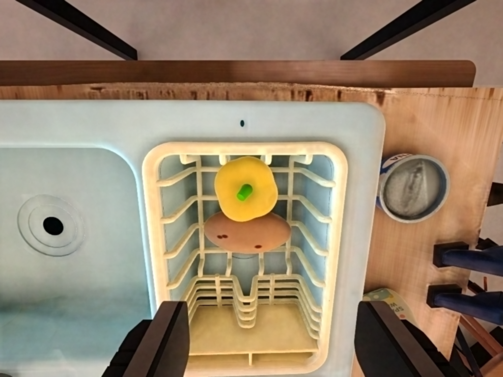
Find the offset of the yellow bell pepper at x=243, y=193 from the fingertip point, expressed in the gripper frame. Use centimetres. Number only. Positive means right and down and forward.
(-1.2, -2.3, +8.5)
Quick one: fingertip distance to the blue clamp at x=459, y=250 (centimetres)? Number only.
27.9
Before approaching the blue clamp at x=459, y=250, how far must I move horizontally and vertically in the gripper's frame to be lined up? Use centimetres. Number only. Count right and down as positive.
(+20.8, +6.1)
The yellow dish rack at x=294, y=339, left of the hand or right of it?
right
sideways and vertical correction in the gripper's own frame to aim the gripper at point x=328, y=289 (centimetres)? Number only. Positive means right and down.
(+4.9, +5.1)
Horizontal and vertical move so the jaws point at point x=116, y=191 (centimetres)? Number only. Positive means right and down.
(-12.6, -0.8)
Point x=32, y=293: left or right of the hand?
left
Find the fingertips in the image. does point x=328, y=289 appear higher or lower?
higher
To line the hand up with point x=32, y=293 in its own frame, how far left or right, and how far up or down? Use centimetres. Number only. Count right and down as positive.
(-21.9, +9.4)
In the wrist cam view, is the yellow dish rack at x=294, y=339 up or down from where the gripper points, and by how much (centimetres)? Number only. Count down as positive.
+10.4
